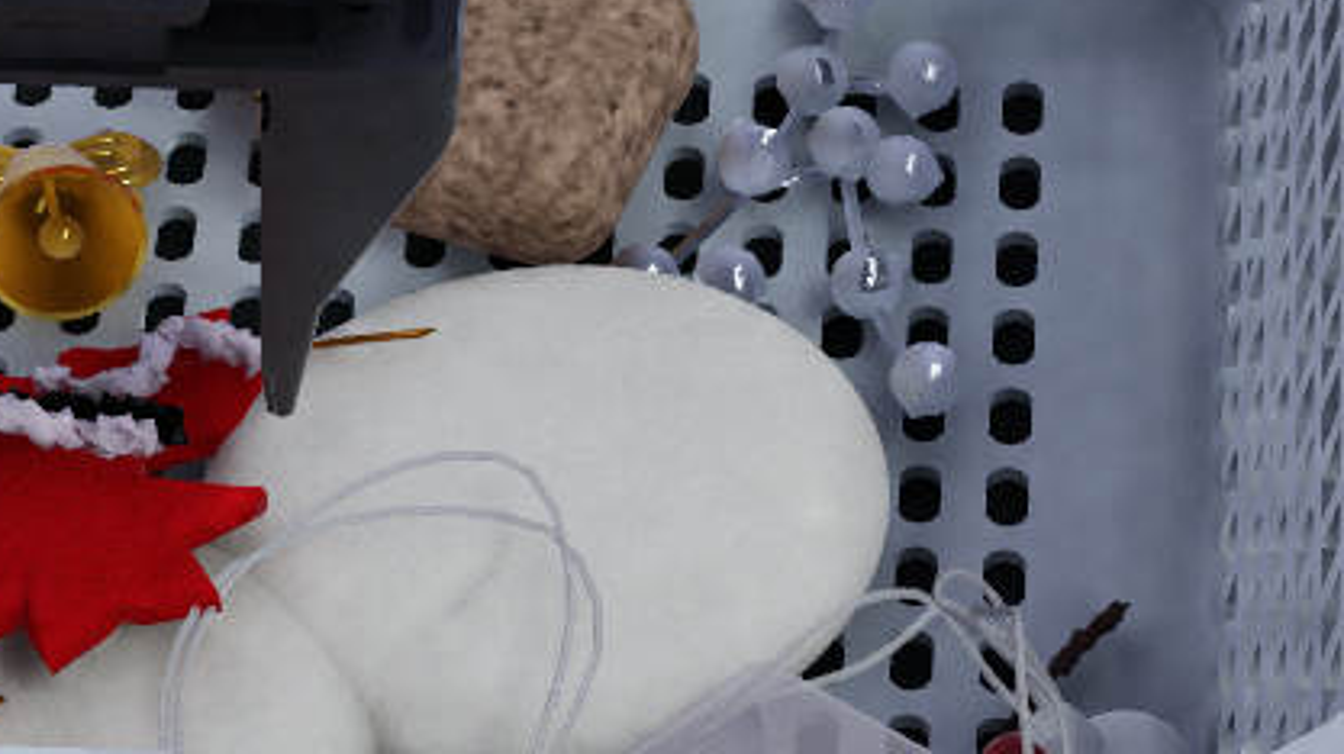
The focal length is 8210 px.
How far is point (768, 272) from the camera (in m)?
1.022
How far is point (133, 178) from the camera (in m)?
1.029
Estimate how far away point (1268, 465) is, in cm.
94.8
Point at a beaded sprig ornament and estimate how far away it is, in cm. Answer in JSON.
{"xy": [846, 149], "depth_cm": 101.7}
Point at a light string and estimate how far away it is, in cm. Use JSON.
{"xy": [1084, 733], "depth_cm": 93.4}
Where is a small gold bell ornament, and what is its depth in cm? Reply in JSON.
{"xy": [66, 240], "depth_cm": 101.4}
